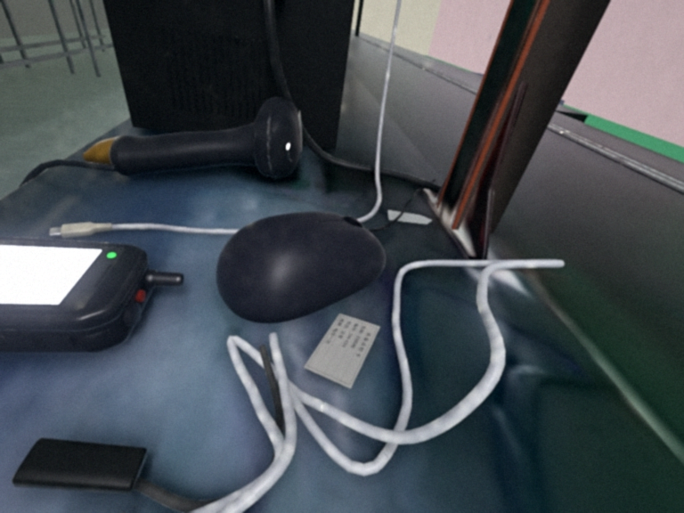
the white cable at pixel (x=367, y=217) z-depth = 28 centimeters
farther from camera (the cable plug at pixel (x=74, y=229) vs the black mouse at pixel (x=318, y=270)) = the cable plug
the handheld barcode scanner at pixel (x=145, y=154) vs point (x=143, y=297) nearer = point (x=143, y=297)
point (x=233, y=479) distance from viewpoint = 12 centimeters
distance camera to point (x=348, y=365) = 15 centimeters
range to point (x=78, y=379) = 14 centimeters
camera-nearest of point (x=345, y=136) and point (x=435, y=268) = point (x=435, y=268)
distance from the white cable at pixel (x=367, y=217) to the black mouse at pixel (x=318, y=270) = 12 centimeters
